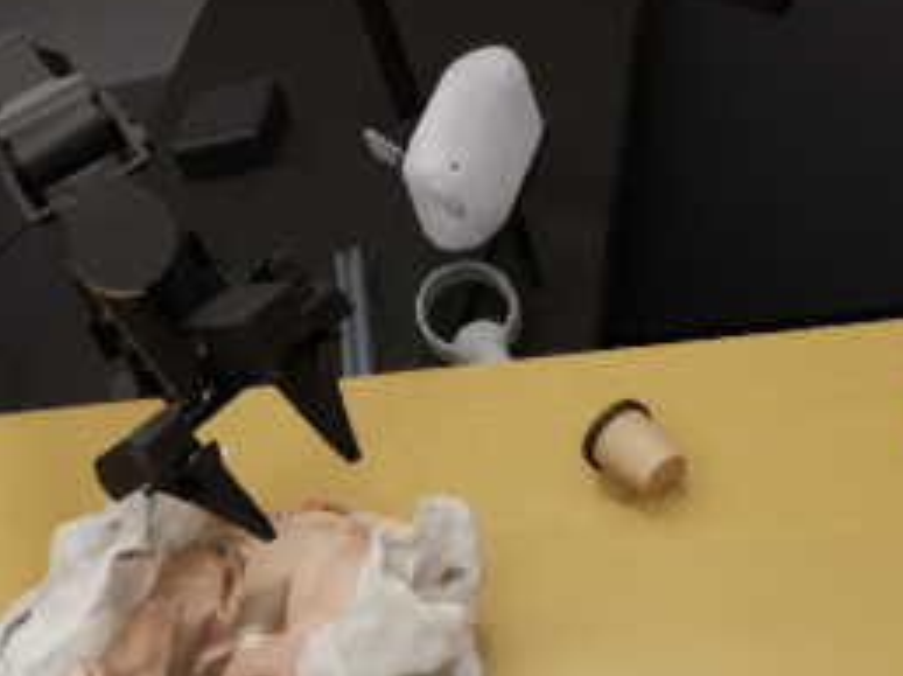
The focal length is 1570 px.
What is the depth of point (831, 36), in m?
2.176
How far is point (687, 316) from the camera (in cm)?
258.7
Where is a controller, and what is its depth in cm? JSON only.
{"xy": [467, 348], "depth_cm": 138.5}
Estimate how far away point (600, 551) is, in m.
1.010
